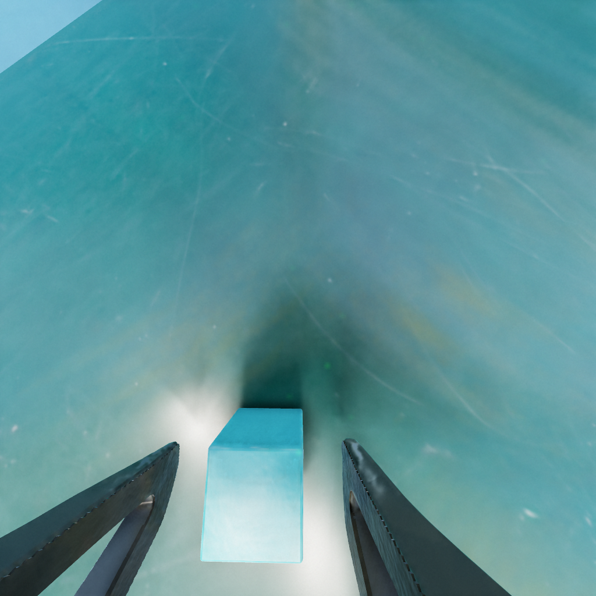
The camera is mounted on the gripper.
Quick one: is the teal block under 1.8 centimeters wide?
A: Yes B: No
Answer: B
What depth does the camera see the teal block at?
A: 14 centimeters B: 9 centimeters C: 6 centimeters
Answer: C
